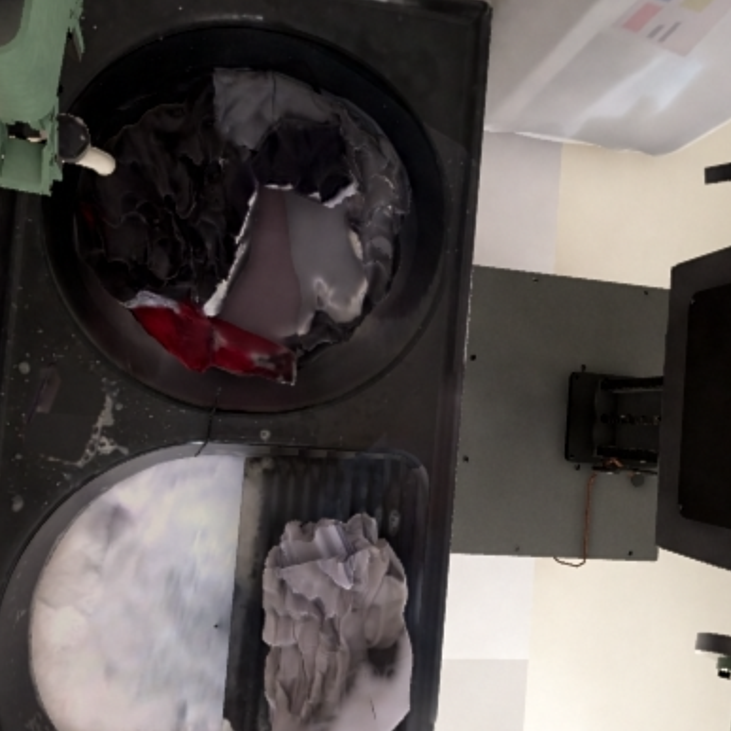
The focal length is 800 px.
> Please determine how far apart point (278, 308) and the red garment located at (167, 320) are. Give it in millimetres. Tell me briefly.
Close to 140 millimetres.
> Where along the depth axis is the crumpled dark purple garment located at (291, 159), counting from the camera (millimetres)? Tell me briefly.
Depth: 991 millimetres.
> Which has the larger depth value, point (350, 393) or point (467, 490)? Tell me briefly.
It's point (467, 490).
> Is the camera more than 2000 millimetres away from the red garment located at (167, 320)? Yes or no?
No
> What depth does the camera see the crumpled pale grey garment located at (337, 696) at (millimetres)? Tell me briefly.
That's 905 millimetres.
> What's the distance to point (601, 301) from the camera position (millimetres)? Tell me briefly.
I'd estimate 1502 millimetres.
> Which sits closer to the camera, point (724, 414) or point (682, 34), in this frame? Tell me briefly.
The nearer one is point (724, 414).
